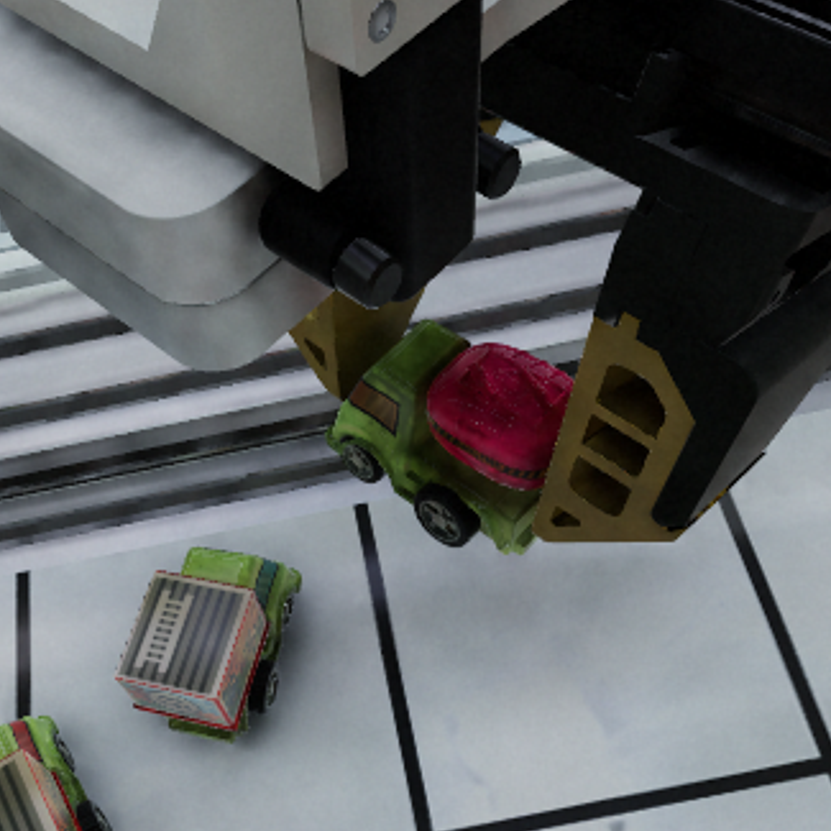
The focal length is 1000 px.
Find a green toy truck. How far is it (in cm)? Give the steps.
Location: (461, 479)
Opposite edges: (419, 524), (479, 342)
Apparent span = sqrt((479 - 419)^2 + (524 - 342)^2) = 192 px
Physical span ≈ 3.8 cm
Distance = focal length * physical span / apparent span = 1000 * 3.8 / 192 = 19.8 cm
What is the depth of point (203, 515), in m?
0.32
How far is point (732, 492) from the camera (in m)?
0.28
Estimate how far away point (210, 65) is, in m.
0.08
